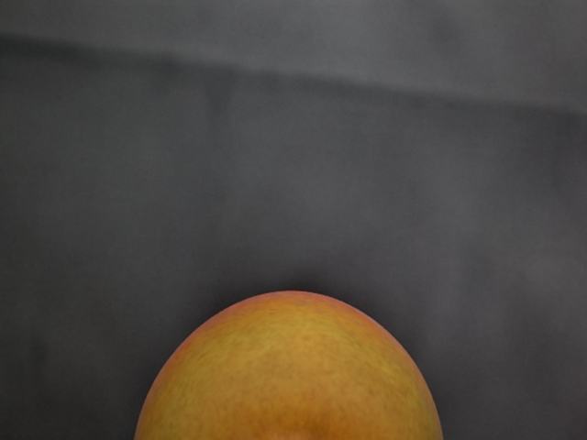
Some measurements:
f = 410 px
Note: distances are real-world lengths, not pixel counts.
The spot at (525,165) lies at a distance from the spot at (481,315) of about 5.3 cm.
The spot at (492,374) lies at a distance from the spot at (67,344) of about 13.9 cm.
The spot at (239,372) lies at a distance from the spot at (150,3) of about 12.8 cm.
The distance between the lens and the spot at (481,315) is 13.4 cm.
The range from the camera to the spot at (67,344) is 13.2 cm.
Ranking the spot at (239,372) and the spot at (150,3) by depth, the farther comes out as the spot at (150,3).
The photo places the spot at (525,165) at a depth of 13.7 cm.
